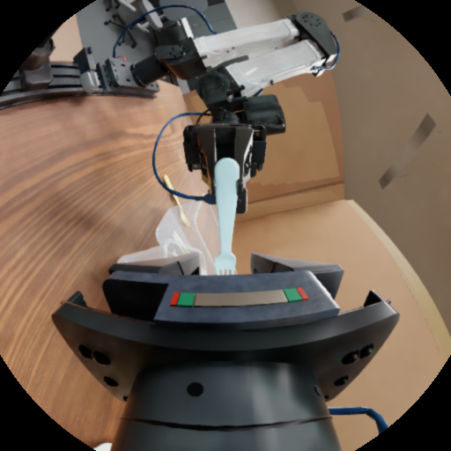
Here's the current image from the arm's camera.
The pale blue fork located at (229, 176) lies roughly 0.071 m from the fingertips.
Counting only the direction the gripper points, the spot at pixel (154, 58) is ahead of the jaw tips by 0.177 m.
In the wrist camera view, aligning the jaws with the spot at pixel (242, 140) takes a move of 0.018 m right and 0.101 m up.
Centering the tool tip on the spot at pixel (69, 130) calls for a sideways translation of 0.218 m left.
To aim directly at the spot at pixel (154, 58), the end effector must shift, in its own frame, up.
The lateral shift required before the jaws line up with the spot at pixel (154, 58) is 0.137 m left.
